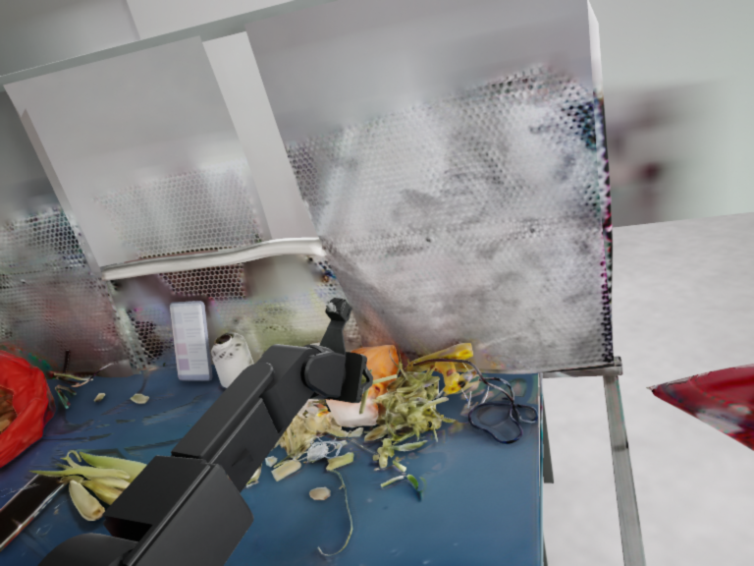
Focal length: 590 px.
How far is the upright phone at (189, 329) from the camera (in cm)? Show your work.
Physical size: about 16.3 cm
Endpoints: (186, 301), (195, 381)
Size in pixels = sqrt((195 - 186)^2 + (381 - 301)^2) = 81 px
Depth = focal length * physical size / size in pixels = 590 * 16.3 / 81 = 118.7 cm
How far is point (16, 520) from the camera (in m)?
0.93
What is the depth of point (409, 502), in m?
0.80
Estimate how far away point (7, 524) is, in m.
0.93
